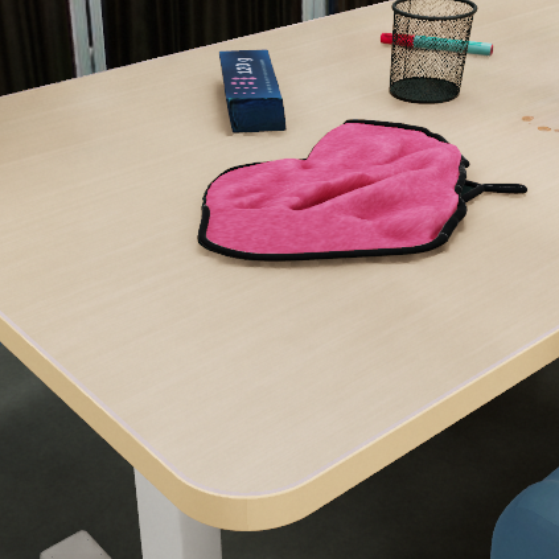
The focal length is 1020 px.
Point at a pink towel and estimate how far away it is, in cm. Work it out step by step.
Pixel: (403, 205)
Edge pixels: (203, 196), (474, 181)
Apparent size = √((474 - 203)² + (196 - 181)²) = 271 px
Real size ≈ 24.3 cm
Distance = focal length · real size / apparent size = 1020 · 24.3 / 271 = 91.5 cm
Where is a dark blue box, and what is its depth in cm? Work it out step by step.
Pixel: (250, 101)
Edge pixels: (225, 95), (278, 87)
Apparent size = √((278 - 225)² + (95 - 87)²) = 54 px
Real size ≈ 5.7 cm
Distance = focal length · real size / apparent size = 1020 · 5.7 / 54 = 107.7 cm
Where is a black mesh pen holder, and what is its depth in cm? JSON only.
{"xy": [430, 87], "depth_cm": 110.3}
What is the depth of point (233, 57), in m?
1.152
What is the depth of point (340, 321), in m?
0.721
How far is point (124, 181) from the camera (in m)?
0.935
